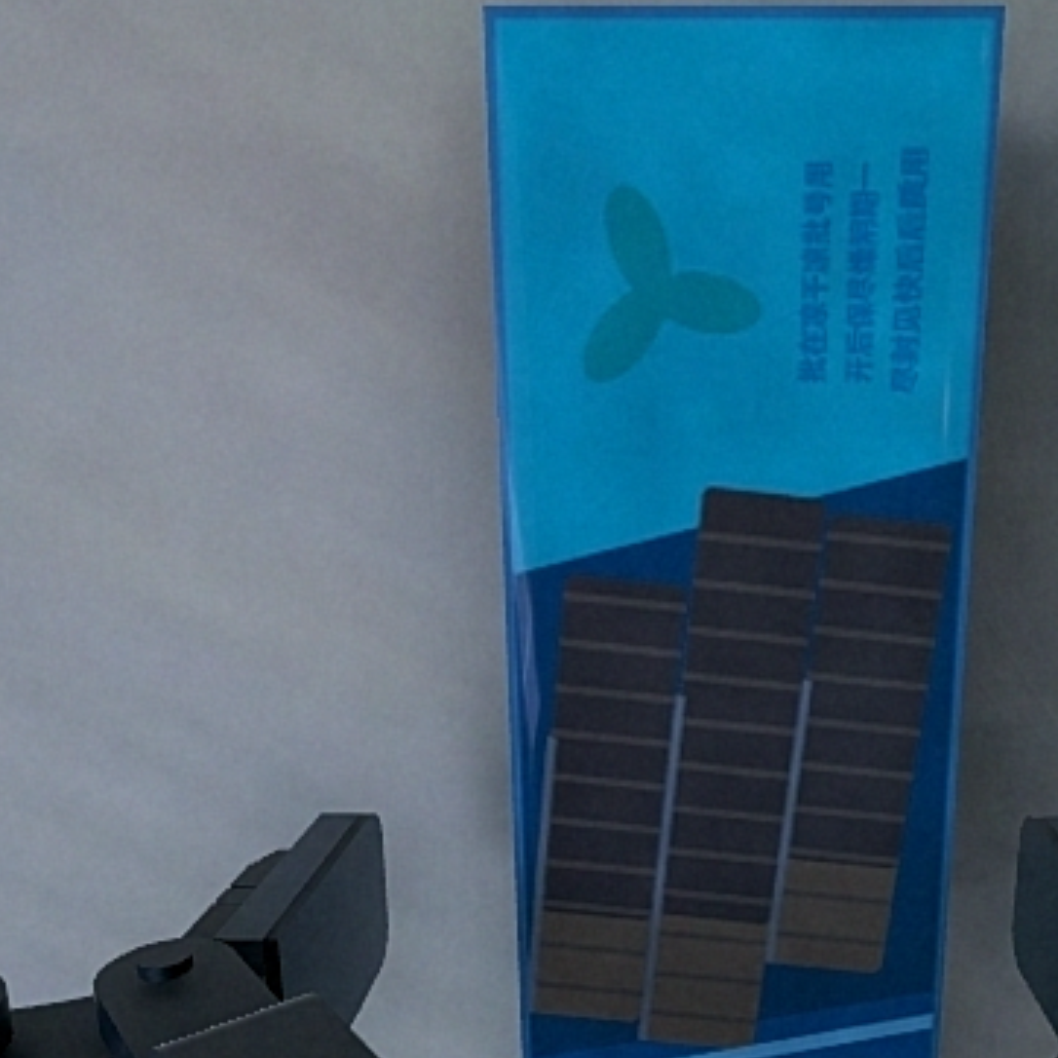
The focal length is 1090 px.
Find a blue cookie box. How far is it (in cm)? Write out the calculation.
Location: (661, 597)
Edge pixels: (503, 562), (970, 562)
Span in pixels = 970 − 503 = 467 px
Real span ≈ 5.3 cm
Depth = focal length × real span / span in pixels = 1090 × 5.3 / 467 = 12.4 cm
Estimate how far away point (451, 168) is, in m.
0.153
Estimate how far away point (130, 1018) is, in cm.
9.3
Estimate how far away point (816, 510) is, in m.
0.122
